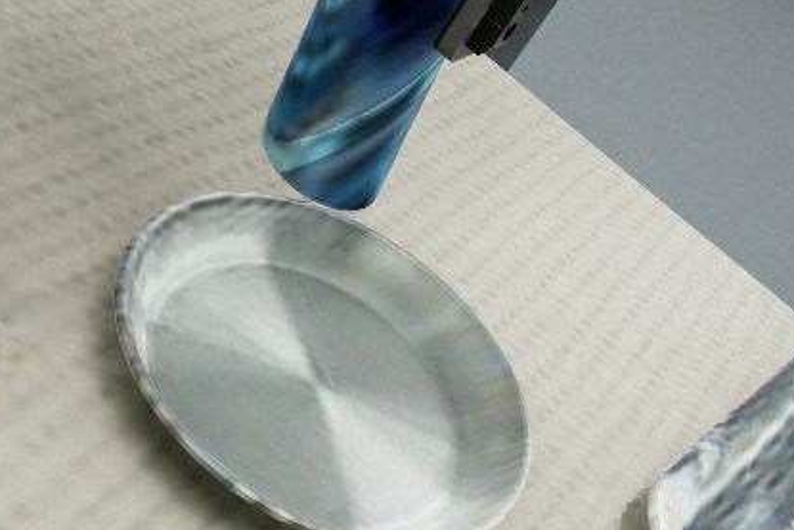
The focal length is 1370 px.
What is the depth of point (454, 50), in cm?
37.1
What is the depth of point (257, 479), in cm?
38.9
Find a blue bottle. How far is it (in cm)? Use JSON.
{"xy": [372, 20], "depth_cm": 37.2}
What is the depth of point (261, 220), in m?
0.467
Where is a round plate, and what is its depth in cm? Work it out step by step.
Pixel: (347, 335)
Endpoints: (132, 237), (512, 509)
Size in pixels = sqrt((512 - 132)^2 + (509 - 237)^2) = 467 px
True size: about 14.2 cm
Distance = focal length * true size / size in pixels = 1370 * 14.2 / 467 = 41.7 cm
